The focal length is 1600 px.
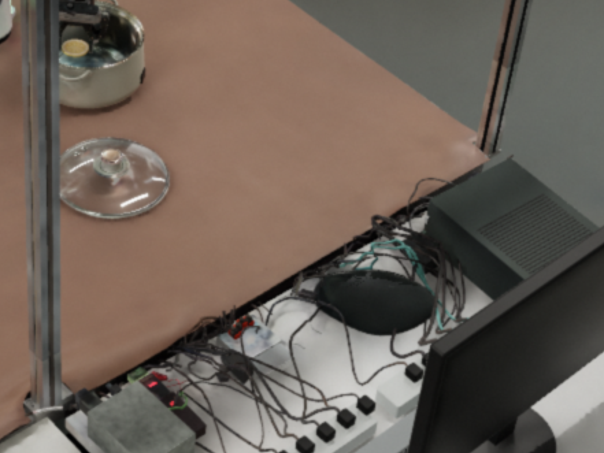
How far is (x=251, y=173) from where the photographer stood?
337.2cm

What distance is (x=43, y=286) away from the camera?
2626 millimetres

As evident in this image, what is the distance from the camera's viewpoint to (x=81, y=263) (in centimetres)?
313.6

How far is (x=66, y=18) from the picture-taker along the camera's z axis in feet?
10.743

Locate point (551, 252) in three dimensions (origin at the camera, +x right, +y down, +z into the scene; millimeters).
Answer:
(489, 51, 3127)

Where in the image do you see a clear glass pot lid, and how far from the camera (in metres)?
(126,169), 3.282 metres

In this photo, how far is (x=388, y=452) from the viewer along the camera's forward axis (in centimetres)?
282.9

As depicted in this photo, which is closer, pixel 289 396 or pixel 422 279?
pixel 289 396

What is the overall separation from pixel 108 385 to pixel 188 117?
822 mm

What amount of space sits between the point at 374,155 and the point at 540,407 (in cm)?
73.3

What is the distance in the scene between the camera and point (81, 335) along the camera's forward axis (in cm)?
300.0

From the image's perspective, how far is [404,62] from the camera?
4923 mm

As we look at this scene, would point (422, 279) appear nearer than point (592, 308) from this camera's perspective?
No

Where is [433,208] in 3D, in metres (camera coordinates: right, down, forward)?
(0.264, -0.036, 3.208)

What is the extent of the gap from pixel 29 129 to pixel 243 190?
0.962m

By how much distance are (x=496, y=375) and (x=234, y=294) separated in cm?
68.5

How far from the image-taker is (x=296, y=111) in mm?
3532
